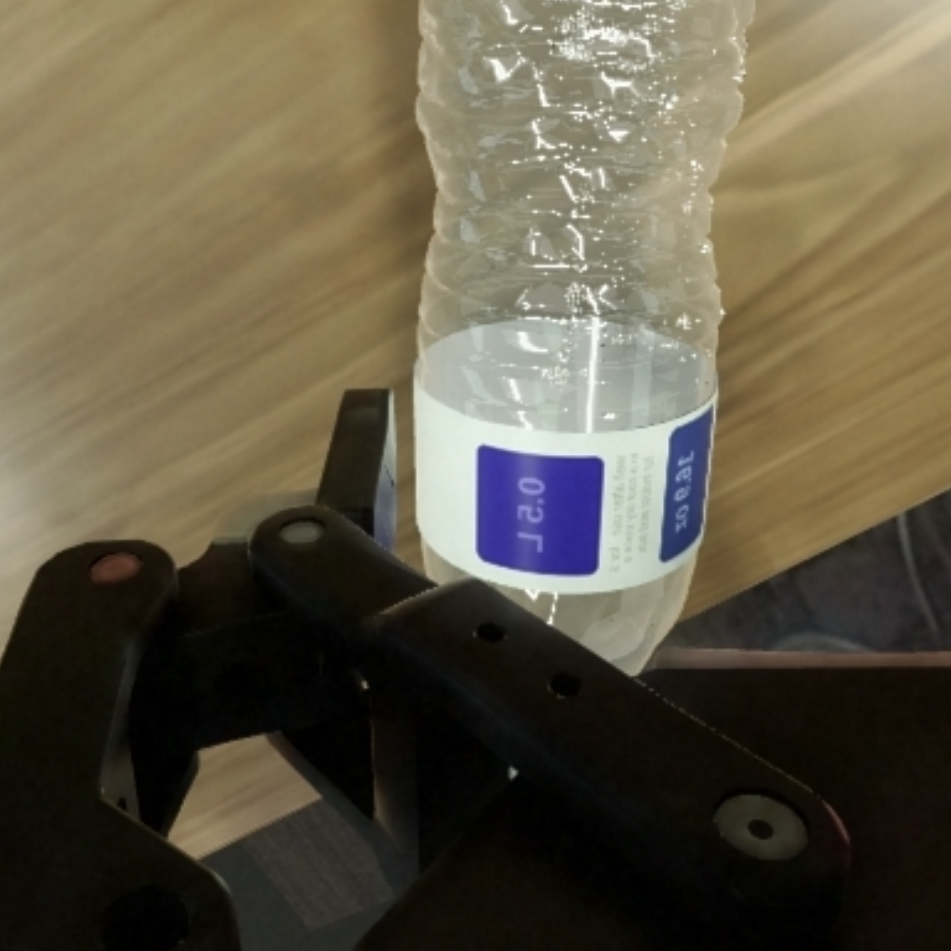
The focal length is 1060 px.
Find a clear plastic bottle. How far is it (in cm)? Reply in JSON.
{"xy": [548, 338], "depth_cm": 19.1}
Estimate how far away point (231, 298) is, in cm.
25.2
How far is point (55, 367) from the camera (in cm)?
25.8
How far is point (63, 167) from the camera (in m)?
0.24
